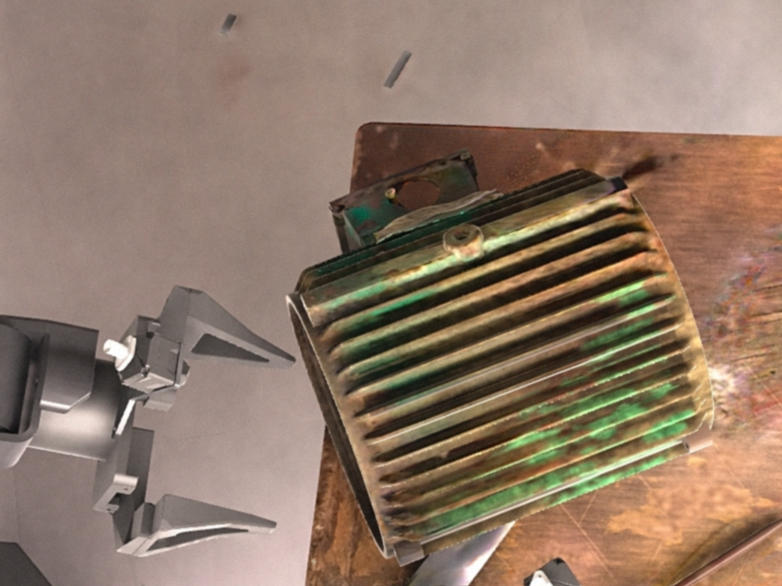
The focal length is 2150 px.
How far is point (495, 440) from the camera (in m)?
1.211
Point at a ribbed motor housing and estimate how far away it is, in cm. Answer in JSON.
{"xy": [452, 428], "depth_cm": 120.6}
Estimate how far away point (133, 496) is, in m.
1.236
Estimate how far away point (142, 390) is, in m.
1.161
